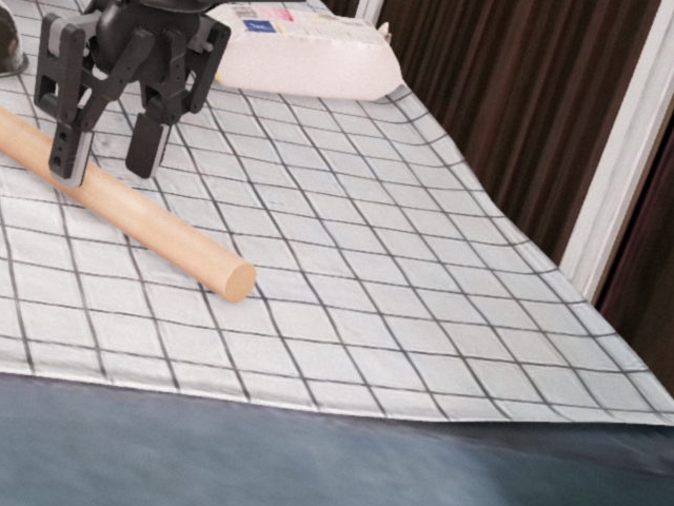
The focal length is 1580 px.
lens-to-spot at pixel (527, 186) distance = 1.35m
foreground pick, the spot at pixel (254, 112) vs the spot at pixel (238, 244) = The spot at pixel (238, 244)
distance between the spot at pixel (315, 432) and the spot at pixel (512, 120) = 0.62m
line length the spot at pixel (278, 99) to the spot at pixel (527, 186) = 0.23m
distance from camera to the spot at pixel (278, 99) = 1.32m
the spot at pixel (315, 432) observed depth = 0.82m
line length the spot at pixel (238, 244) to the spot at pixel (471, 451) = 0.24m
estimated depth of the spot at pixel (512, 120) = 1.38m
